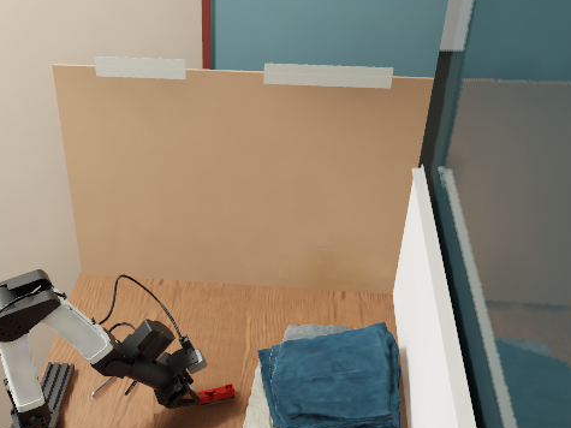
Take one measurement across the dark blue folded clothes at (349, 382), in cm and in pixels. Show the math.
Real span ~ 28.9 cm
Edge pixels: (265, 396), (400, 375)
Apparent span = sqrt((400 - 265)**2 + (396 - 375)**2) = 137 px
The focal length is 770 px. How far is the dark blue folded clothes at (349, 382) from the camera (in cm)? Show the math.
Distance from the camera = focal length * real span / apparent span = 770 * 28.9 / 137 = 162.4 cm
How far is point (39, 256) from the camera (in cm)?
207.0
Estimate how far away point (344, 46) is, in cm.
161.7
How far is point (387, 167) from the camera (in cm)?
176.6
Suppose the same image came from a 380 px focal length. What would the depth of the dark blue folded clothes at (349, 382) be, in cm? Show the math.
Distance from the camera = focal length * real span / apparent span = 380 * 28.9 / 137 = 80.2 cm
